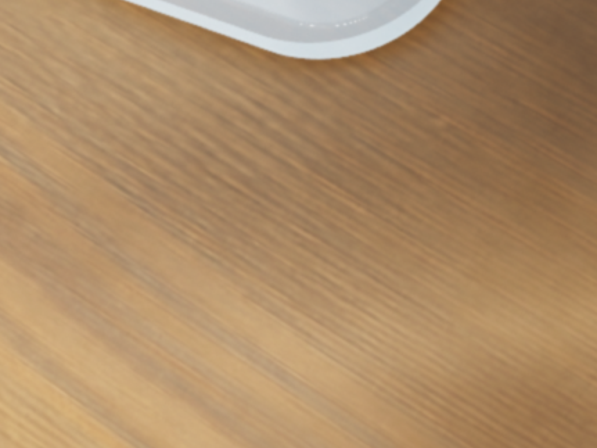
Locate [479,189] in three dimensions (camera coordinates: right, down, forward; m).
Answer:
(0.027, -0.005, 0.299)

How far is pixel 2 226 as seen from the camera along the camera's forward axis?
0.308m

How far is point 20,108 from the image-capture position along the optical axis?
1.036ft

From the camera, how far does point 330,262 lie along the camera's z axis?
29.8 centimetres

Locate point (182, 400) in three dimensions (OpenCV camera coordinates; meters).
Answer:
(-0.017, 0.026, 0.293)

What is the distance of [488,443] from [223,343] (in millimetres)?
42

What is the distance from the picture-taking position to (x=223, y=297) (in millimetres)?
299

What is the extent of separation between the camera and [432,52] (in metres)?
0.309

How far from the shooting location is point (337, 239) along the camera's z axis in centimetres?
29.9

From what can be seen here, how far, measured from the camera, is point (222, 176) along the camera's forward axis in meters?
0.306

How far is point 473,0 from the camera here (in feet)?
1.022

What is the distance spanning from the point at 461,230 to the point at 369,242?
0.014 meters

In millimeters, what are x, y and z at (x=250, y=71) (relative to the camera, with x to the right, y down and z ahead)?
(-7, -23, 312)

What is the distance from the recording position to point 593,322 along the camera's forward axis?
289 mm
